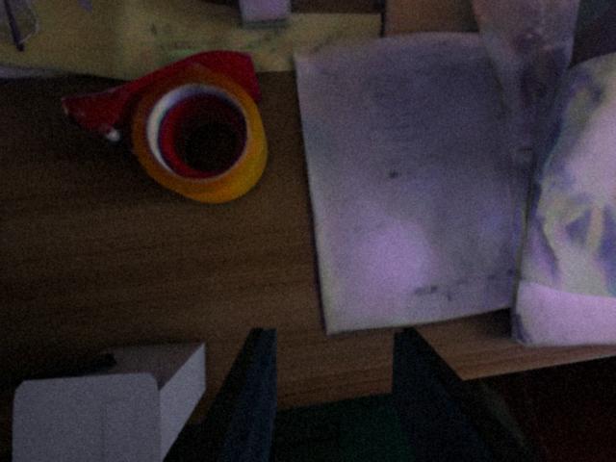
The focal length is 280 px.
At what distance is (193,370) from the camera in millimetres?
252

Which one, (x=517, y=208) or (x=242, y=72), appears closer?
(x=242, y=72)

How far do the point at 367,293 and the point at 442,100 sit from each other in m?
0.23

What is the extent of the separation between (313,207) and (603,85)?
25.1 cm

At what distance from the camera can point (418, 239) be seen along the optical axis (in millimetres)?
299

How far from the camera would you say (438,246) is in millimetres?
300

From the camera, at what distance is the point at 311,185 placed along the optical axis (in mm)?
296

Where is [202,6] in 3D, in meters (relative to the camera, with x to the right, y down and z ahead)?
(-0.115, -0.245, 0.300)

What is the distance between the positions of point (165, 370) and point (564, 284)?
0.35m

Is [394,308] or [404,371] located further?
[394,308]

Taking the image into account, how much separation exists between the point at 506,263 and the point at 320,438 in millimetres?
815

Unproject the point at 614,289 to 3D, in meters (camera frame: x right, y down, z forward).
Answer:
(0.238, 0.045, 0.214)

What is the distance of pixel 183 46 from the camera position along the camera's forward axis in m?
0.30

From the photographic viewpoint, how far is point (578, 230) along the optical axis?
0.737 ft

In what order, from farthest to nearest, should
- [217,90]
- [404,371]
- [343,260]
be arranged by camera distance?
[343,260], [217,90], [404,371]

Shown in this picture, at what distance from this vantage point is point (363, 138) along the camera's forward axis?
301mm

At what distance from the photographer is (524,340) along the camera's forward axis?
0.936 feet
